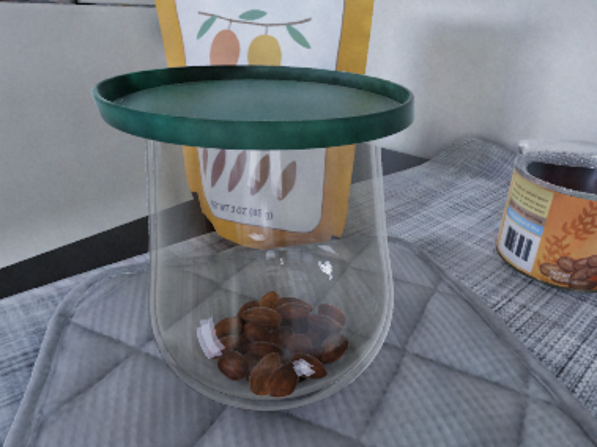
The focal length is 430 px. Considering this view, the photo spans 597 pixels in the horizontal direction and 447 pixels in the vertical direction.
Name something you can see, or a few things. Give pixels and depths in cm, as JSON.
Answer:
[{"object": "round green lid", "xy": [356, 104], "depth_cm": 13.4}, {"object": "open can", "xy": [577, 251], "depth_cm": 22.4}]

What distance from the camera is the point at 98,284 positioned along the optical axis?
9.44 inches

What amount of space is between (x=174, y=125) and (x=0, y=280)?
0.228 m

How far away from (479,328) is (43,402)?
0.186 m

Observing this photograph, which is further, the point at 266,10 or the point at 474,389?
the point at 266,10

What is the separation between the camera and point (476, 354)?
18.0 cm

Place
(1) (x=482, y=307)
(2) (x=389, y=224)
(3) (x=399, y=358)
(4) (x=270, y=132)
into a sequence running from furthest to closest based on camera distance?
(2) (x=389, y=224)
(1) (x=482, y=307)
(3) (x=399, y=358)
(4) (x=270, y=132)

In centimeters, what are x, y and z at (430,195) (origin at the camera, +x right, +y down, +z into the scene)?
(12.0, -2.4, 36.7)

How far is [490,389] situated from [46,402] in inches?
6.80

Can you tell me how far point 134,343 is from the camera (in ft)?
0.651

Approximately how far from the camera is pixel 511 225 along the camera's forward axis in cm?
25.7

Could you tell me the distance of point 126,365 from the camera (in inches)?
7.29

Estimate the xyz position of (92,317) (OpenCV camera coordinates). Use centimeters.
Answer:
(-9.5, 4.5, 21.6)

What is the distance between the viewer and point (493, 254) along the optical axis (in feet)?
0.909

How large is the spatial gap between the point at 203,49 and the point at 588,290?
0.906ft

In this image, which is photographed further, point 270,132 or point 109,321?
point 109,321

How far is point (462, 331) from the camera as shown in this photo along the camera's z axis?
0.633ft

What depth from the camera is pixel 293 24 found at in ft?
0.811
